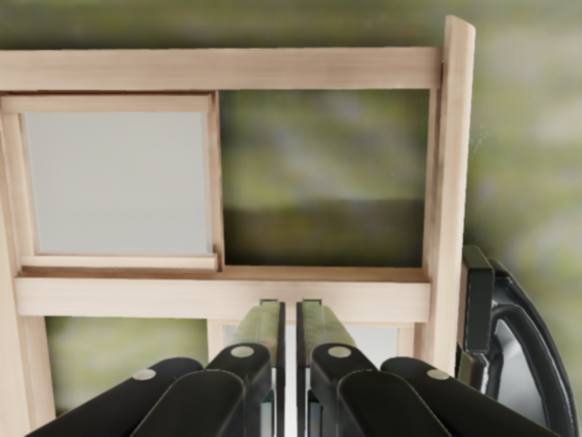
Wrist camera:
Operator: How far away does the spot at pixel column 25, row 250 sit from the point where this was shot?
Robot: 18.6 centimetres.
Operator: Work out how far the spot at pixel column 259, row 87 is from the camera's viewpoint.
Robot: 16.7 centimetres.
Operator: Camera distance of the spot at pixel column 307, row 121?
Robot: 19.0 centimetres.
